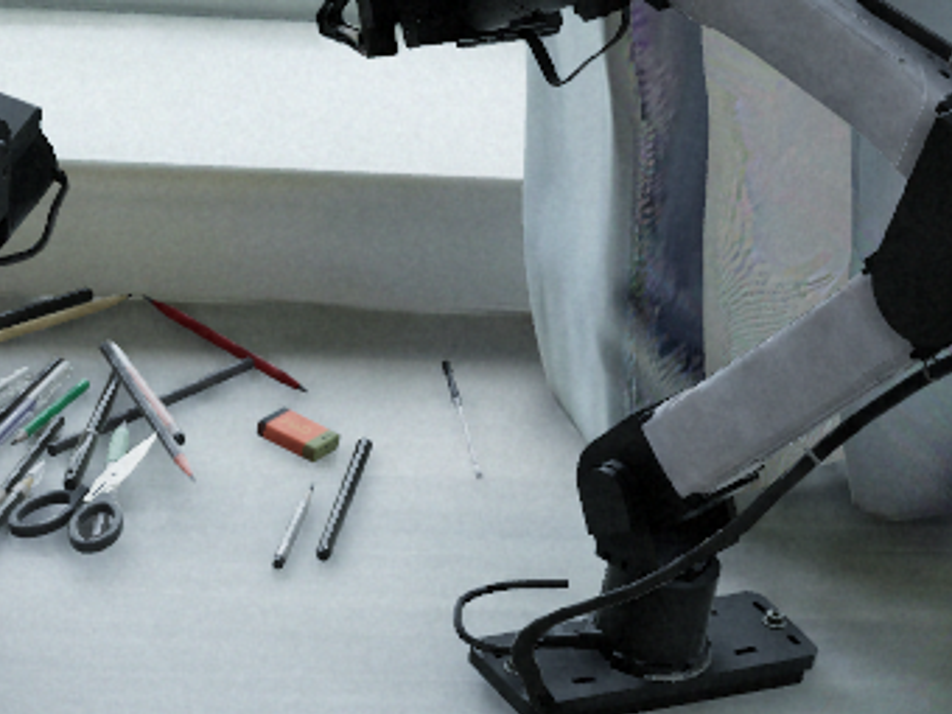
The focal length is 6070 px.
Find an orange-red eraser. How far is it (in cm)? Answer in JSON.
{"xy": [312, 435], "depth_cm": 356.2}
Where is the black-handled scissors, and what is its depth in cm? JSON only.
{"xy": [82, 497], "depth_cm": 345.4}
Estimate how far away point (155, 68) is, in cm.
372.6
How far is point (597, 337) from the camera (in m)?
3.537
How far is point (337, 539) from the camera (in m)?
3.477
